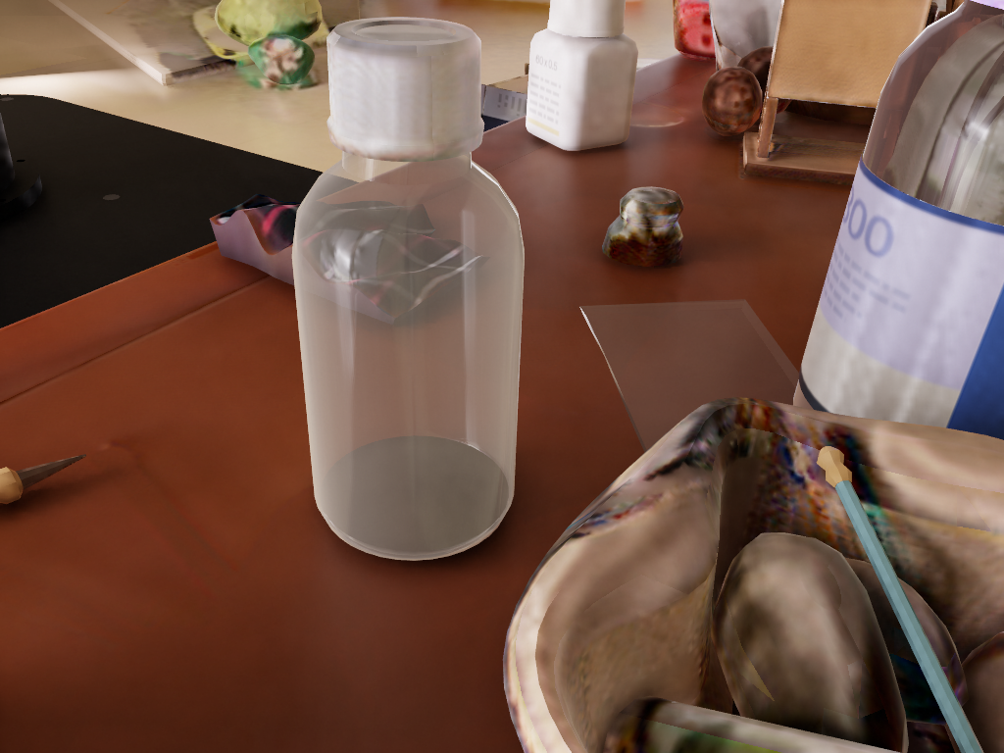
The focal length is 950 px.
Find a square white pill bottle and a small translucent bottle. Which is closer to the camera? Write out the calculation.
Square white pill bottle: at (593, 101), depth ≈ 44.6 cm
Small translucent bottle: at (434, 458), depth ≈ 18.9 cm
Compare the depths: 18.9 < 44.6
Closer: small translucent bottle
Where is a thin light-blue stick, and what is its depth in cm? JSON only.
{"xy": [831, 466], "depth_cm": 16.5}
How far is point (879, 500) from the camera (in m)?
0.17
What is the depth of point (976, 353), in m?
0.20
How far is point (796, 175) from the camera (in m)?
0.43
